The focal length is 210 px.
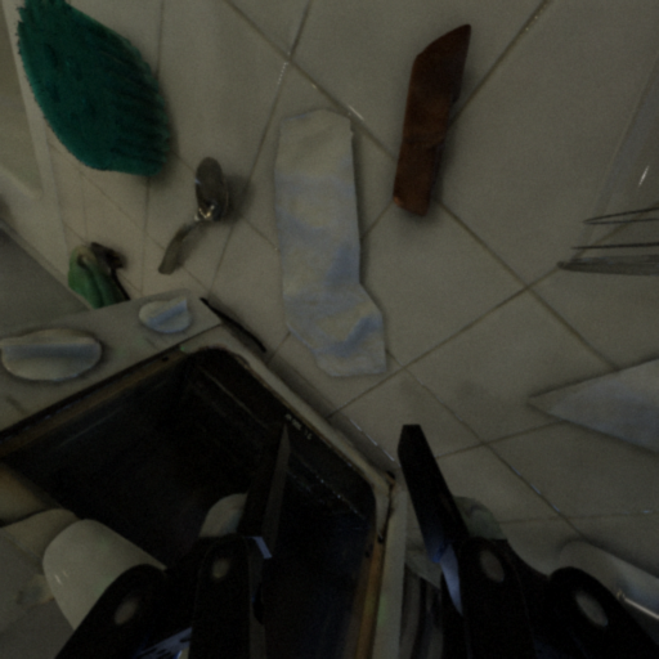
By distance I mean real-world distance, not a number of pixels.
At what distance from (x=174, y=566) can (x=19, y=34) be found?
36.5cm

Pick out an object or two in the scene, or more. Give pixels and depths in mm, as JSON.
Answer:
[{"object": "white sheet", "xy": [321, 295], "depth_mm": 193}, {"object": "crumpled white paper", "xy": [636, 397], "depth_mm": 137}, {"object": "green scrubber", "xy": [93, 121], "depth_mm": 173}, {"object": "green cloth", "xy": [79, 279], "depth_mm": 336}, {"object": "metal spoon", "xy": [214, 184], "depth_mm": 192}]

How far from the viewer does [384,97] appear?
0.13m

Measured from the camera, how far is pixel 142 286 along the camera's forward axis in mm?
318

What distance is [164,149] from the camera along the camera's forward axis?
0.657 feet

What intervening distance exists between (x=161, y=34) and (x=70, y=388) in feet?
0.90

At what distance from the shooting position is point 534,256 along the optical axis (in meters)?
0.14

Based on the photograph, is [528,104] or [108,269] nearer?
[528,104]

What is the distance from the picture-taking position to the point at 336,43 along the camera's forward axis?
0.419ft

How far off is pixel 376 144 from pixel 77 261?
454 mm

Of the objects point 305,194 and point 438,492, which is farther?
point 305,194

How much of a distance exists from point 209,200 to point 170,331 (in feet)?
0.44

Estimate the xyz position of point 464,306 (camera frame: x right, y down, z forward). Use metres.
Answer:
(0.105, -0.018, 0.163)

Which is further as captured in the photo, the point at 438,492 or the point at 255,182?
the point at 255,182

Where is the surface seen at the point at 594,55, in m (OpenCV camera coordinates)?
(0.124, -0.128, 0.097)

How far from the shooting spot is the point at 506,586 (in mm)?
49

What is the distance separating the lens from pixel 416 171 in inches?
4.77

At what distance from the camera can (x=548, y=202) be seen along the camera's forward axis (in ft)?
0.40
